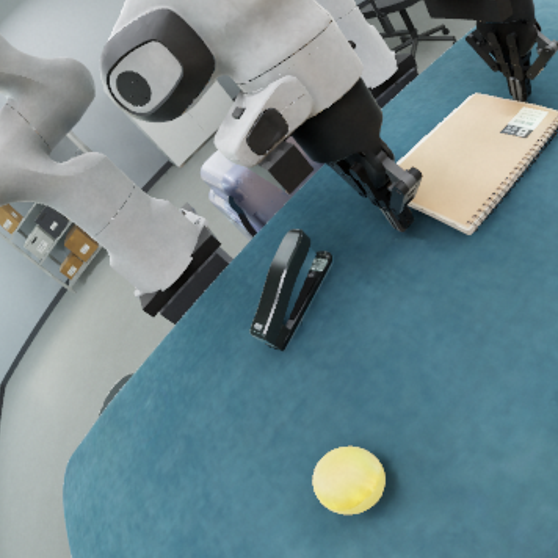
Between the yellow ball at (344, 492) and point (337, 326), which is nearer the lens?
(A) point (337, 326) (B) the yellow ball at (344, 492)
(B) the yellow ball at (344, 492)
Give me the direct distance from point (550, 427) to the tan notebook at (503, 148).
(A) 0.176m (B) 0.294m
(B) 0.294m
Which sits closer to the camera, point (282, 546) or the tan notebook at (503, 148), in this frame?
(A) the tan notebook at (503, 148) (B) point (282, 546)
(B) point (282, 546)
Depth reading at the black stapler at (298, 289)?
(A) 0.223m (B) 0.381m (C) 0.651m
(B) 0.381m
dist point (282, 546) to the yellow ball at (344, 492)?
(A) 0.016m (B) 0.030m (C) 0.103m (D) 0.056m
(C) 0.103m
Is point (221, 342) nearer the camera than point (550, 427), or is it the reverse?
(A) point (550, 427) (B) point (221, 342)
(A) point (550, 427)
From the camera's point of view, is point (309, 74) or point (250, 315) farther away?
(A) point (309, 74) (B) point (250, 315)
(B) point (250, 315)
